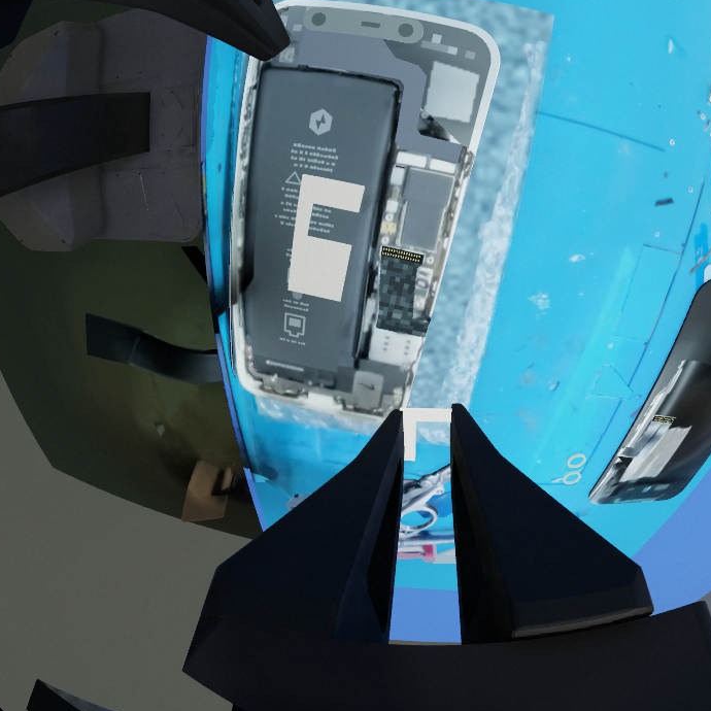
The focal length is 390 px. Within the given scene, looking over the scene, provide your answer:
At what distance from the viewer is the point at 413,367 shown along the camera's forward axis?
5.43 inches

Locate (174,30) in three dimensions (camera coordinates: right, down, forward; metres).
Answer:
(-0.368, -0.577, 0.485)

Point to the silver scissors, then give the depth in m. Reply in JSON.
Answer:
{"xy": [414, 500], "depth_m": 0.193}

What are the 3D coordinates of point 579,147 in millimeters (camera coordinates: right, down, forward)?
(68, -66, 94)

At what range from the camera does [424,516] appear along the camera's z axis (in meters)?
0.205

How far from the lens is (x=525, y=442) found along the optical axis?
0.543 ft

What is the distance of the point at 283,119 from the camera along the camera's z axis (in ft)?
0.323

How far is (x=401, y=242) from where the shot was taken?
114 millimetres

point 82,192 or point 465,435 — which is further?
point 82,192

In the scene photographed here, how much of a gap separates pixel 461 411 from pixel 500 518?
48 millimetres

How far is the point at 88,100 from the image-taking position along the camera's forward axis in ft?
1.393

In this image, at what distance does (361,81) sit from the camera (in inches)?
3.51

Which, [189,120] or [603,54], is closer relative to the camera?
[603,54]

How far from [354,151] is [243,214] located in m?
0.042

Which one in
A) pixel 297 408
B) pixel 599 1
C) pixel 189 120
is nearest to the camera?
pixel 599 1

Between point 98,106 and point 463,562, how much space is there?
2.437 feet

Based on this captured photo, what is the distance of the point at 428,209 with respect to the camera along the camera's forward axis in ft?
0.349

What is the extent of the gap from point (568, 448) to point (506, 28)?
17.8cm
